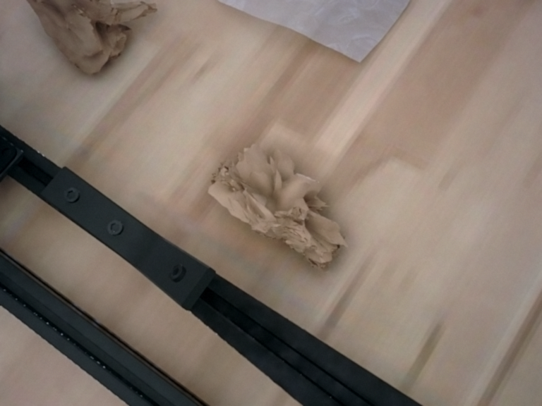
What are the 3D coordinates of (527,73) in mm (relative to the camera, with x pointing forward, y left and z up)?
(317, -155, 78)

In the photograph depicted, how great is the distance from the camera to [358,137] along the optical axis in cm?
30.9

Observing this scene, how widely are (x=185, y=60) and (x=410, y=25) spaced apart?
142 millimetres

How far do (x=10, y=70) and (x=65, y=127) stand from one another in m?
0.055

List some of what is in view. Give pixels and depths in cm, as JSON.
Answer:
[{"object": "brown crumpled paper", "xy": [94, 29], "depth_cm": 30.5}]

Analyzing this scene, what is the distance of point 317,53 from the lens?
323 millimetres

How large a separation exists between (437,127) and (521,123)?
0.049 meters

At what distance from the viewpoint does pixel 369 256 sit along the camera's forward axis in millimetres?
290

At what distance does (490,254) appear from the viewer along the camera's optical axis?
11.39 inches

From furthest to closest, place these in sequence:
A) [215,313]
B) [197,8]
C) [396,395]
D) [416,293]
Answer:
[197,8], [416,293], [215,313], [396,395]

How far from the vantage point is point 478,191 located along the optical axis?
29.9cm

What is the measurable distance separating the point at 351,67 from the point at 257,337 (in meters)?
0.191

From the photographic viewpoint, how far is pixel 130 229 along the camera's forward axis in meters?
0.271

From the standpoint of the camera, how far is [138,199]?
30.2cm

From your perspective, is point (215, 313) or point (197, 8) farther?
point (197, 8)

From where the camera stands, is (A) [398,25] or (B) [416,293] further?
(A) [398,25]

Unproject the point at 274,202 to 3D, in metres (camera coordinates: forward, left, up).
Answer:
(0.273, -0.002, 0.000)

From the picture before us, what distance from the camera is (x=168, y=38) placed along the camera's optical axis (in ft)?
1.077
